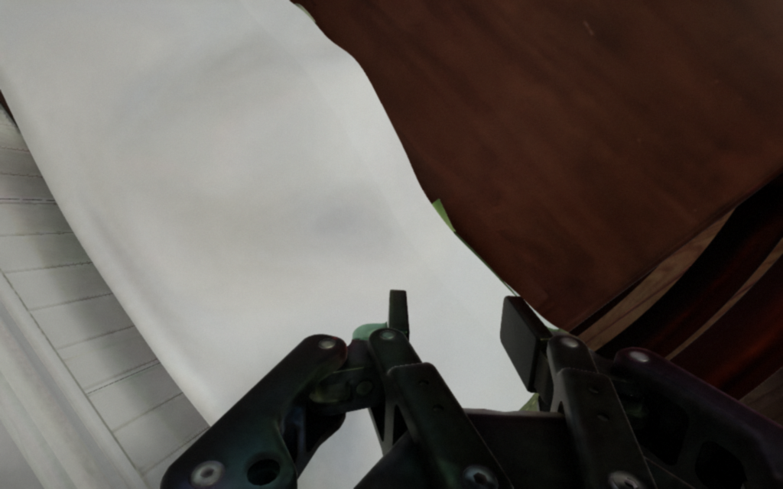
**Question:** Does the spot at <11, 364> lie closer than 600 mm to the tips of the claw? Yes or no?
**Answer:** yes

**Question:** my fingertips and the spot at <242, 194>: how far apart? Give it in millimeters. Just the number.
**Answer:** 188

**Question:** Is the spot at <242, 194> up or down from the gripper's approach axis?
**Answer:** up

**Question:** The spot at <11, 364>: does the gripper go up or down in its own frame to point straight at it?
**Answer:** down

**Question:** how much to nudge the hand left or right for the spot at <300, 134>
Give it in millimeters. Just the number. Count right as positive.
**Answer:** -93

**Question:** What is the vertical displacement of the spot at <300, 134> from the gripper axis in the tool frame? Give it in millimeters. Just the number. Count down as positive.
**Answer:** -76

